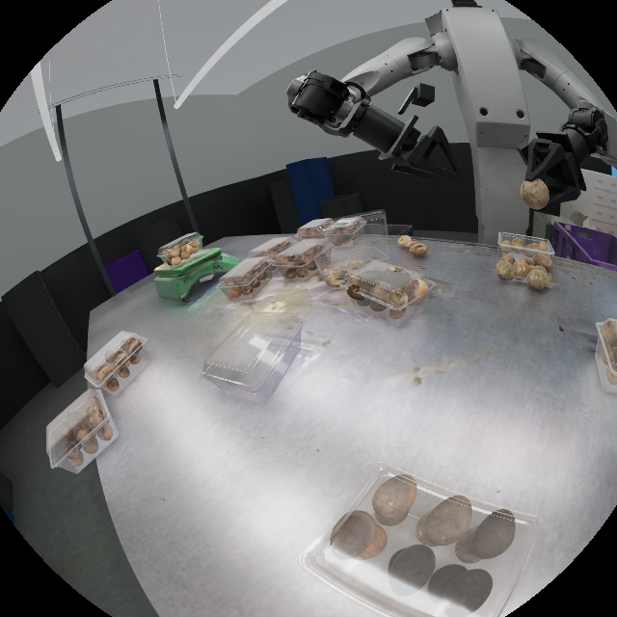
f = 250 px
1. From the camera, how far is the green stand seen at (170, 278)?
765 mm
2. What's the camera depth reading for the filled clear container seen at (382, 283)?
411 mm
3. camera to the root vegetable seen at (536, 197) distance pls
219 mm
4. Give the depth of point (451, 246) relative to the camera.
680 mm
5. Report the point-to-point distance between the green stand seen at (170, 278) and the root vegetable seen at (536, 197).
955 mm
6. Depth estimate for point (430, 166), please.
252 mm
